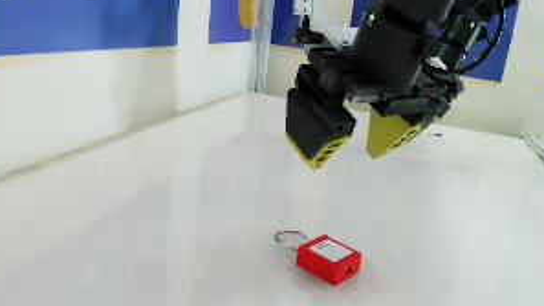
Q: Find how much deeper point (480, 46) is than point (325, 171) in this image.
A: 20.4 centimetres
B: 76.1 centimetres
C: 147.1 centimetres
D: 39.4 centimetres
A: D
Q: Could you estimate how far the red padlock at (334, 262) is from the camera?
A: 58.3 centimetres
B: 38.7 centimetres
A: B
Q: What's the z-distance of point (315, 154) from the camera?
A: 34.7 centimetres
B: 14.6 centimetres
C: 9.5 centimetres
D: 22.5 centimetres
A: A
